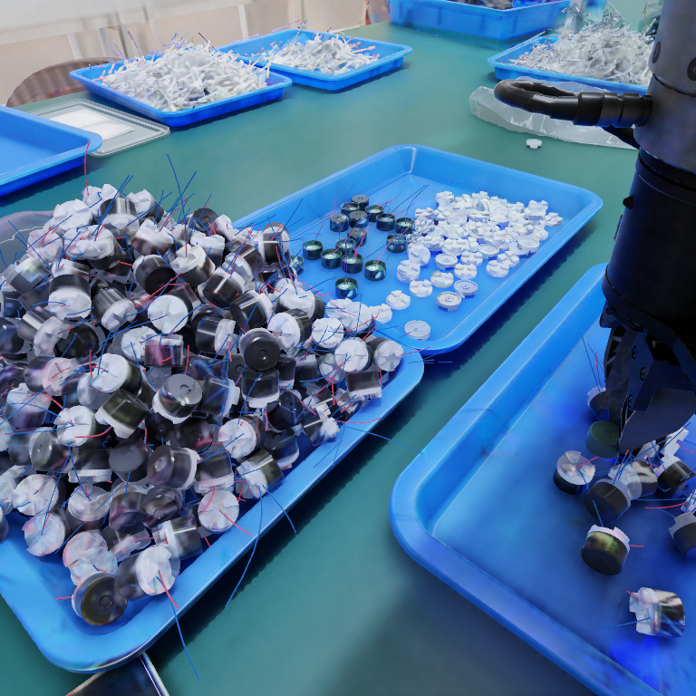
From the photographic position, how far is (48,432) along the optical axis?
0.857 feet

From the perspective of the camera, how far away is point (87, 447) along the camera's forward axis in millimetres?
263

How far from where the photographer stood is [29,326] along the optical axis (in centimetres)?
27.6

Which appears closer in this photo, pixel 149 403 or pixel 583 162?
pixel 149 403

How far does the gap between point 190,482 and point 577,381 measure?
27.1 cm

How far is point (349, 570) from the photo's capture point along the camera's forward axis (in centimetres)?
28.0

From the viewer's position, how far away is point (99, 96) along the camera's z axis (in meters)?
0.92

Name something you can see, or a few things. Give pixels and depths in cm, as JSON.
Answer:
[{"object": "buzzer", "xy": [256, 356], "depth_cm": 27.8}, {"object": "dark green cylinder", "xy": [595, 439], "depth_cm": 30.3}]

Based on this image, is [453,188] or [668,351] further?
[453,188]

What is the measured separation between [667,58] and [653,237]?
0.06 meters

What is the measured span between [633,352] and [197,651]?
247mm

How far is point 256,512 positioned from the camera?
0.891 ft

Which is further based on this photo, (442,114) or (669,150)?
(442,114)

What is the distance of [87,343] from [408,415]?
201 millimetres

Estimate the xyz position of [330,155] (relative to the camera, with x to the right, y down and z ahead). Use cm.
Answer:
(-2.3, -25.5, 71.0)

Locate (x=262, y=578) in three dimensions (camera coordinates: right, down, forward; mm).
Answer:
(-44, 119, 277)

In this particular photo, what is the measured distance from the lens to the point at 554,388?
0.38 m

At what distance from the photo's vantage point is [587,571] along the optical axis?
0.903 ft
